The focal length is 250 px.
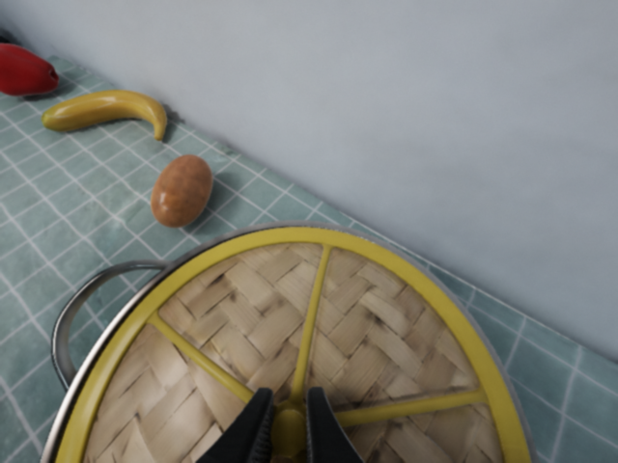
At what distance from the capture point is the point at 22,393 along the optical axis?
21.3 centimetres

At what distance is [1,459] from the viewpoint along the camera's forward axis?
0.192 m

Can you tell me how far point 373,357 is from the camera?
0.390ft

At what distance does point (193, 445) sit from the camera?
0.102 metres

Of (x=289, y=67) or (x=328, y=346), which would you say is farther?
(x=289, y=67)

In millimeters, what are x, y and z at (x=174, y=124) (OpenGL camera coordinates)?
(-213, 168, -391)

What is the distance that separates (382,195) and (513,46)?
5.69 inches

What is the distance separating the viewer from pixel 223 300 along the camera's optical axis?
0.459 feet

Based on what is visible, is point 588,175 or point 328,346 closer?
point 328,346

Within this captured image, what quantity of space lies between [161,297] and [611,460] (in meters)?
0.353

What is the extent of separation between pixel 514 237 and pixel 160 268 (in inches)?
11.15

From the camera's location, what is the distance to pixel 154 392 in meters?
0.117

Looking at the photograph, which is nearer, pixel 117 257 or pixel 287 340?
pixel 287 340

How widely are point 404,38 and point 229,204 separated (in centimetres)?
24.3

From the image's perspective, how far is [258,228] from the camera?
0.210 meters

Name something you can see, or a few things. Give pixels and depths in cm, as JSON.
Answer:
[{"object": "red bell pepper", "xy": [15, 70], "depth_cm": 38.3}, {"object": "yellow banana", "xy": [89, 112], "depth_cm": 36.6}, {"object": "orange brown oval food", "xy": [179, 193], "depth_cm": 25.7}]

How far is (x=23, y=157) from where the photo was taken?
35.5cm

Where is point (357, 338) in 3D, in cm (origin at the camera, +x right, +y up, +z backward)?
(2.4, -5.3, -12.3)
